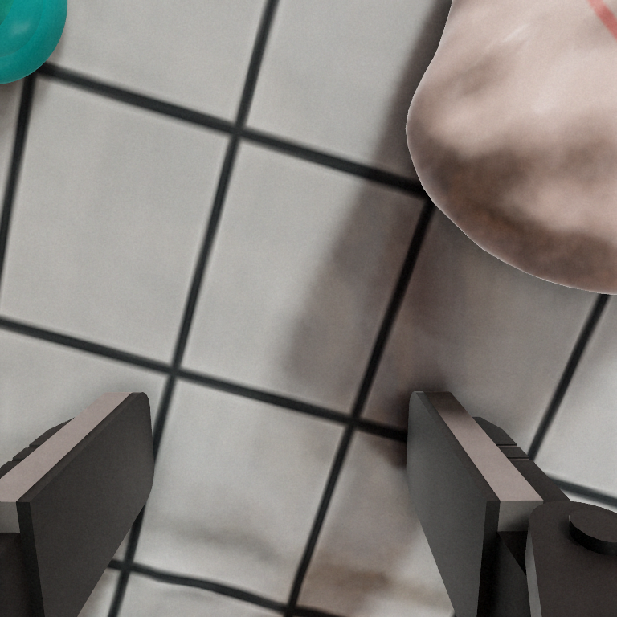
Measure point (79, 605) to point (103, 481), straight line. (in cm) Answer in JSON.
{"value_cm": 1.6}
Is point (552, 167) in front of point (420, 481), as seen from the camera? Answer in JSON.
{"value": true}
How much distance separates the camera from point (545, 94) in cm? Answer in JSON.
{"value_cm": 5.2}
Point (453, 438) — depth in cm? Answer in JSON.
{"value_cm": 6.6}
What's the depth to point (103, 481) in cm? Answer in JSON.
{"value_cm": 6.9}
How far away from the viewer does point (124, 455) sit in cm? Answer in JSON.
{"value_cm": 7.7}
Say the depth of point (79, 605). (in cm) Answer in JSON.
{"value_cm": 6.2}
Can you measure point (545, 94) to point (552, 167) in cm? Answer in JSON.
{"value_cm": 0.8}
